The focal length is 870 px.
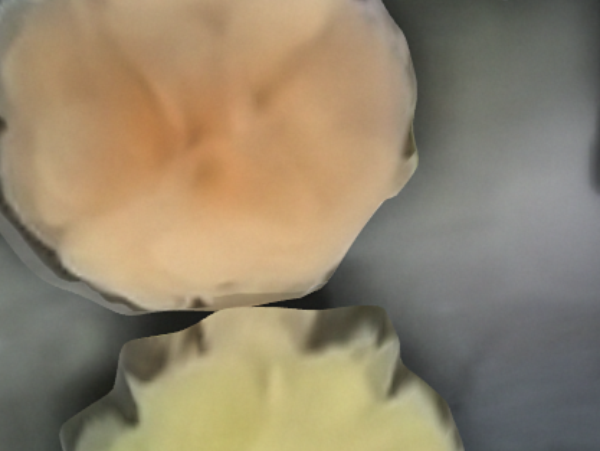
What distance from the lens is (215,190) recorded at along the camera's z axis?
0.320 feet

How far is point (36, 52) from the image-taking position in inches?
3.61

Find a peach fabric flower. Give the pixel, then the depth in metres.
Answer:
[196,65], 0.091 metres

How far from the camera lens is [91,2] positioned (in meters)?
0.089

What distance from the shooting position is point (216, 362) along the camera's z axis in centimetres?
10.2

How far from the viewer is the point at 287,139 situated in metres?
0.095

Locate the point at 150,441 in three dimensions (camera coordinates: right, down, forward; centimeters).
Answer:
(-1.8, 2.6, 10.4)

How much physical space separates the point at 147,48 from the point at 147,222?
0.021 m

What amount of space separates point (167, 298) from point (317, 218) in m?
0.022

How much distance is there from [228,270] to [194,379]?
0.044ft

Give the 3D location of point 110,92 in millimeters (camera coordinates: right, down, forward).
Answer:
(-20, -14, 93)

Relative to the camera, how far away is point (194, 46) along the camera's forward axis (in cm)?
9.0

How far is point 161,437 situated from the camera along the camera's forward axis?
0.103 m

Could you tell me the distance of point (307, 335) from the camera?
0.102 m

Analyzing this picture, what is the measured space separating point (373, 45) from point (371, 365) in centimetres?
3.7
